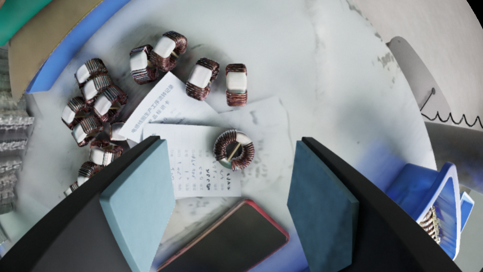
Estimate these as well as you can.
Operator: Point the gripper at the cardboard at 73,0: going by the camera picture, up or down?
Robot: Go up to aim at the cardboard at 73,0.
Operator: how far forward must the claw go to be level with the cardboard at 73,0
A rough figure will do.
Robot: Approximately 9 cm.
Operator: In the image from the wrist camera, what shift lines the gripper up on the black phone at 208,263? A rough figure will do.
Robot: Move 3 cm to the left and 17 cm down.
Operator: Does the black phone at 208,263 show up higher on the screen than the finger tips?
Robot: No.
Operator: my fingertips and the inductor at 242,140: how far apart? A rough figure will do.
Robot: 10 cm from the fingertips.
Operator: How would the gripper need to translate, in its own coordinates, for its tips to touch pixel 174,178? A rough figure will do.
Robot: About 5 cm to the left, 5 cm down and 9 cm forward.
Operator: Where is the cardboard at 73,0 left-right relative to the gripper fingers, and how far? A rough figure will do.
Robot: Roughly 17 cm to the left.
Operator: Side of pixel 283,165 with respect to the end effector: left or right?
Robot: I'm going with right.
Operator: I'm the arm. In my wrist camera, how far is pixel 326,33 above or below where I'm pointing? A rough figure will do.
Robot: 9 cm up in the tool frame.
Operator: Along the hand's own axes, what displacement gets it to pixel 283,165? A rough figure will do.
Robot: In the end effector's frame, the offset from the fingertips to pixel 283,165 is 5 cm to the right, 5 cm down and 11 cm forward.
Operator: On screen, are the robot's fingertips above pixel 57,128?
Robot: No.
